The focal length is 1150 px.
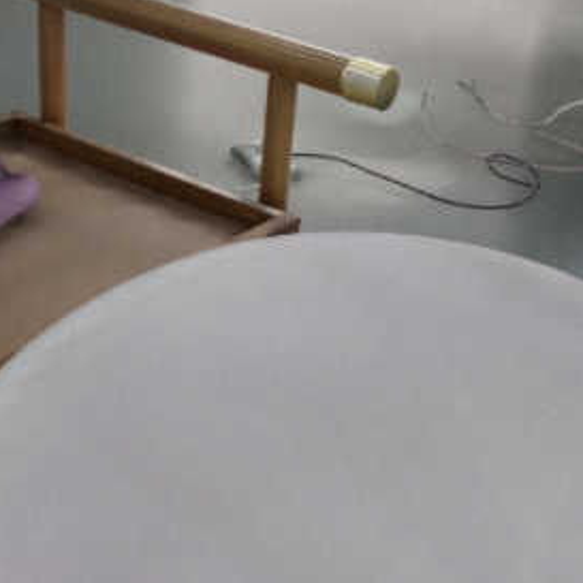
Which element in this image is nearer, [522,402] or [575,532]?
[575,532]

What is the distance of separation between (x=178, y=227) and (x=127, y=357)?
1.024 feet

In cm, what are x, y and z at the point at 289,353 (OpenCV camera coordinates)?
(-0.1, 3.0, 56.3)

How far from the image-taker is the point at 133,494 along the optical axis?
46.8 centimetres

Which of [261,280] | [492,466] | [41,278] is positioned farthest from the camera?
[41,278]

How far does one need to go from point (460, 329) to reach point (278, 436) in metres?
0.14

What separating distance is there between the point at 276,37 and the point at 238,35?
0.096 ft

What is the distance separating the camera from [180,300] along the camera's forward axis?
59.3 cm

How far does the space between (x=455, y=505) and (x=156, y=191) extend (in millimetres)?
483

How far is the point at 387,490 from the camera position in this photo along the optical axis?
48.4cm

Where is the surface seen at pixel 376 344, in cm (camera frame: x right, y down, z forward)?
(4.3, 2.7, 57.7)

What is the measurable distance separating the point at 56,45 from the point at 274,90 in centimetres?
22.4

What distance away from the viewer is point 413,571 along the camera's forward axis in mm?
446

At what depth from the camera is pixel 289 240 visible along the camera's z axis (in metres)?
0.66

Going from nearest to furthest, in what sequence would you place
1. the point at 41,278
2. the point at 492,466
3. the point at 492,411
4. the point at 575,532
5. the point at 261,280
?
1. the point at 575,532
2. the point at 492,466
3. the point at 492,411
4. the point at 261,280
5. the point at 41,278

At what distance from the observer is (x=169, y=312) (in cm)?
58.2

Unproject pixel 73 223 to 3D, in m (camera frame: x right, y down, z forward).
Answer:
(-0.157, -0.050, 0.842)

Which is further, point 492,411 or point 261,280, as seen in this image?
point 261,280

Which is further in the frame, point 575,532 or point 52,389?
point 52,389

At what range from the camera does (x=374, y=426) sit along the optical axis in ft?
1.71

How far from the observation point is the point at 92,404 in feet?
1.69

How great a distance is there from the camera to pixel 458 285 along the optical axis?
0.64m

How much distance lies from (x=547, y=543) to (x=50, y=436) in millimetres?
212
